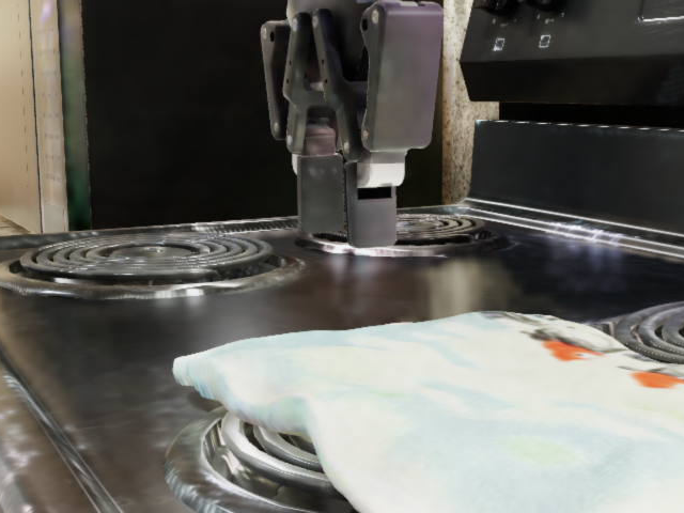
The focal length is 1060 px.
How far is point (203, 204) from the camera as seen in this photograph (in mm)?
1157

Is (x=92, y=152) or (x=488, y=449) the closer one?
(x=488, y=449)

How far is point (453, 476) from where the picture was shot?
0.30m

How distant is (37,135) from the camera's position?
1.18 m

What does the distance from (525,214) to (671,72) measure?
0.23 metres

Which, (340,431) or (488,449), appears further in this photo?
(340,431)

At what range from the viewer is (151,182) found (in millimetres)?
1126

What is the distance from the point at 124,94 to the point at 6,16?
281 mm

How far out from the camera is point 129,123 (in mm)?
1106

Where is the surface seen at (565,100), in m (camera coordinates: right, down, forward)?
(0.203, -0.141, 0.959)

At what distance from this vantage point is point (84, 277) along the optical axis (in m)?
0.71

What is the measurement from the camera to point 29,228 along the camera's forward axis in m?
1.27

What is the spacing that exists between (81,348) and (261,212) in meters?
0.64

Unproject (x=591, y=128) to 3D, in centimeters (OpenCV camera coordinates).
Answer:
(22.3, -11.4, 94.5)

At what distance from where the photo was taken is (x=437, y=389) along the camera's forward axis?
0.39m

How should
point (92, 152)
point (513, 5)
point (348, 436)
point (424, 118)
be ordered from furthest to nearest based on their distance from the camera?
point (92, 152) → point (513, 5) → point (424, 118) → point (348, 436)

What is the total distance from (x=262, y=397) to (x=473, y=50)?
744mm
